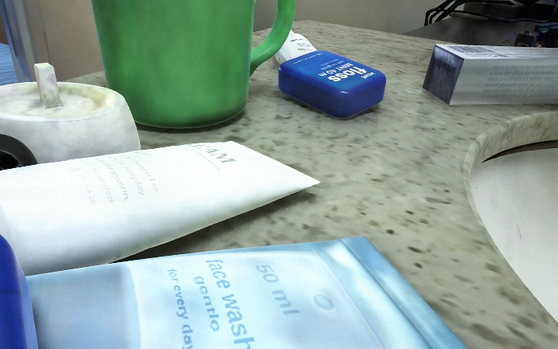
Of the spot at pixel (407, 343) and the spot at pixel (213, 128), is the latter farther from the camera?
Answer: yes
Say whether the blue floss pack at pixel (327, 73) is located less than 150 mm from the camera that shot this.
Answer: no
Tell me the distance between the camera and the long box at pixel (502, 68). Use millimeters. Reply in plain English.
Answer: About 251 mm from the camera.
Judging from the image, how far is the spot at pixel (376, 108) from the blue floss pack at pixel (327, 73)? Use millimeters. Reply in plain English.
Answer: That's roughly 36 mm.
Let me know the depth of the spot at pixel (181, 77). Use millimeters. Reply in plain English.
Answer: About 182 mm from the camera.
